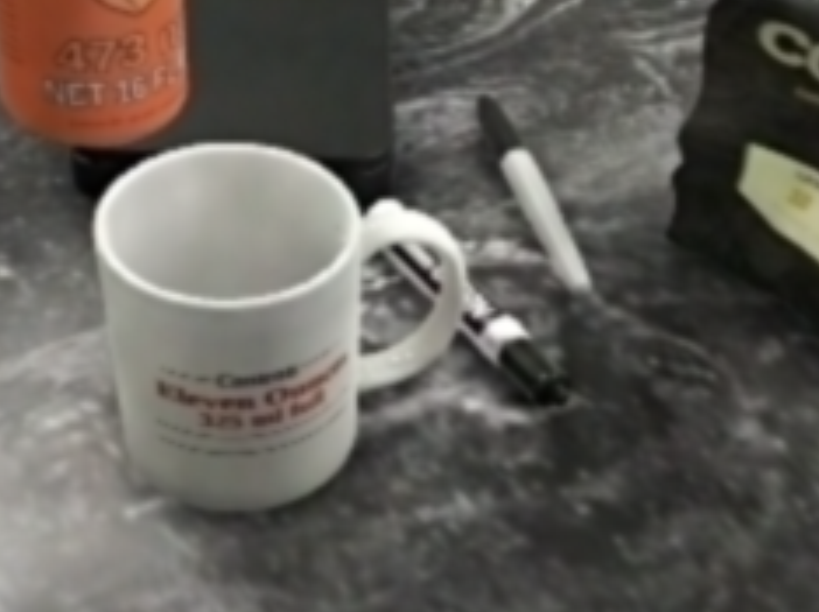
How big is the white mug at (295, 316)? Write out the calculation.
Physical size ≈ 11.9 cm
Endpoints: (112, 345), (465, 290)
Size in pixels = √((465 - 112)² + (345 - 290)²) = 357 px
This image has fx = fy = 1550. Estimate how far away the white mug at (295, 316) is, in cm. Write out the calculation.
Distance from the camera = focal length × physical size / size in pixels = 1550 × 11.9 / 357 = 51.7 cm
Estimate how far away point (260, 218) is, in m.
0.532
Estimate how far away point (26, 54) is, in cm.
53.3
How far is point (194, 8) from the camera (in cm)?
68.7
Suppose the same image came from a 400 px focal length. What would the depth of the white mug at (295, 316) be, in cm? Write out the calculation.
Distance from the camera = focal length × physical size / size in pixels = 400 × 11.9 / 357 = 13.3 cm
